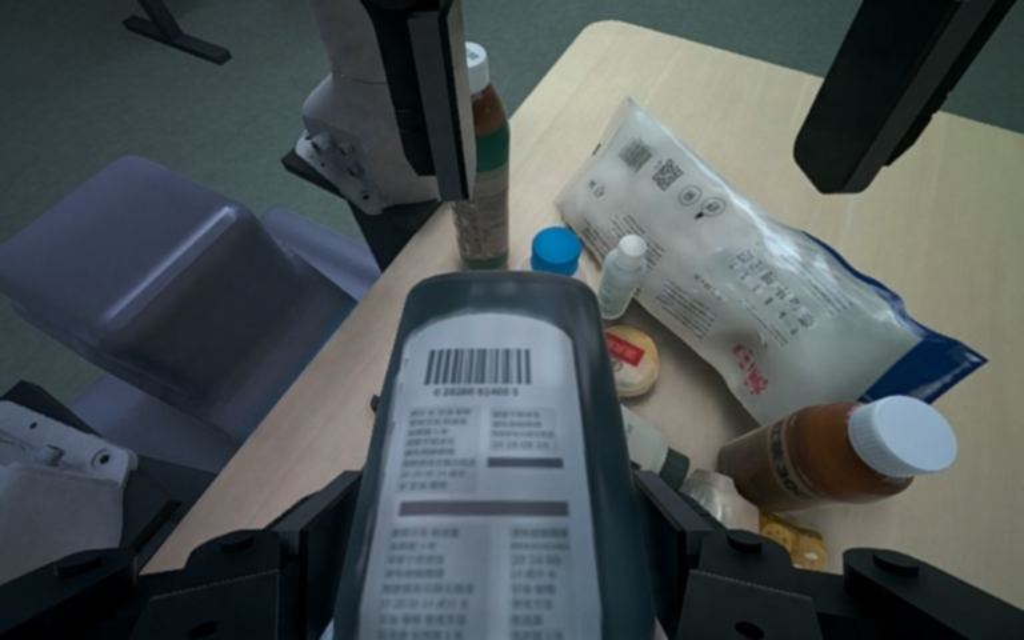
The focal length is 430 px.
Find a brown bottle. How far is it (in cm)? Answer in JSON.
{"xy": [776, 462], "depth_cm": 28.0}
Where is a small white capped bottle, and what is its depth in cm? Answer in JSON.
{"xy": [620, 283], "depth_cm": 37.5}
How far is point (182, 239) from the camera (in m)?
0.453
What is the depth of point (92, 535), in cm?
31.8
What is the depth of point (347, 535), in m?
0.092
